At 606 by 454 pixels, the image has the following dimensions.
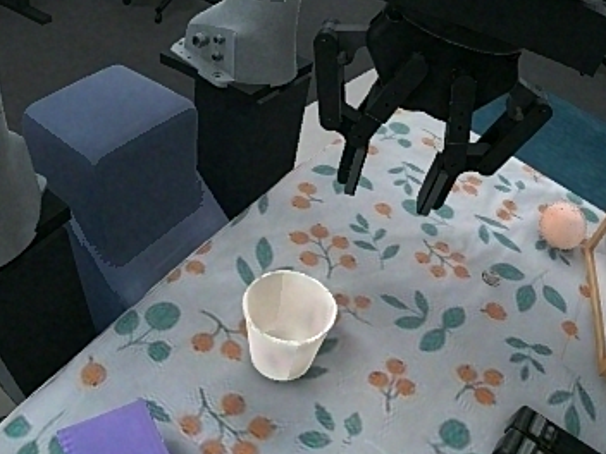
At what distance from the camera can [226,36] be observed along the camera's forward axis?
29.66 inches

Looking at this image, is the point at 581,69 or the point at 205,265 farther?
the point at 205,265

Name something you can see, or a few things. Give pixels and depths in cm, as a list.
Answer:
- white cup [276, 306]: 46.5 cm
- pale peach ball [567, 227]: 60.2 cm

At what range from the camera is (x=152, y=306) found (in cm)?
49.1

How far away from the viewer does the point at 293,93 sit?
0.85m

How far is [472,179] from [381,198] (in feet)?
0.53

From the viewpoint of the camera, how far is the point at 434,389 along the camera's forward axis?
464mm

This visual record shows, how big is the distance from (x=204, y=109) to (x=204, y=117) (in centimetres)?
1.7

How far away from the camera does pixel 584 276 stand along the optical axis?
1.999ft

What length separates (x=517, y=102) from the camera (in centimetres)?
26.2

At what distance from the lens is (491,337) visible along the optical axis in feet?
1.70

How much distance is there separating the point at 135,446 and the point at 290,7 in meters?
0.63

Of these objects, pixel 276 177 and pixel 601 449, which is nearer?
pixel 601 449

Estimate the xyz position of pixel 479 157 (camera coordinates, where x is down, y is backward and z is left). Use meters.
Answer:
(-0.042, -0.289, -0.102)

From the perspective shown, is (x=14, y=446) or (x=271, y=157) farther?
(x=271, y=157)

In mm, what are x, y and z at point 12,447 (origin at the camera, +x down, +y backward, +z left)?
(178, -366, 252)

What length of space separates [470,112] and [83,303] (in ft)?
1.81

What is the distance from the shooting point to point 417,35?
0.24 metres
